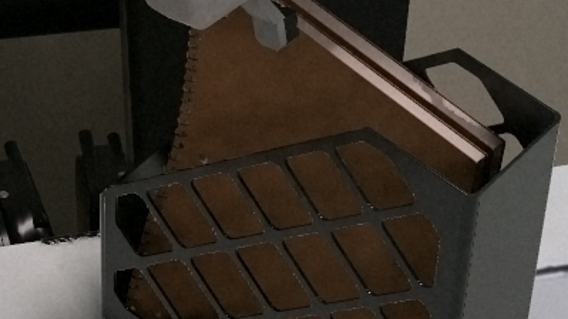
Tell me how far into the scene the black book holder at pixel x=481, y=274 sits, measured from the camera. 5.8 feet
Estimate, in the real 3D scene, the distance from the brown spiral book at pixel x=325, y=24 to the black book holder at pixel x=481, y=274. 0.5 feet
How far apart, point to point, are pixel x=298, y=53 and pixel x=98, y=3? 2.7 feet
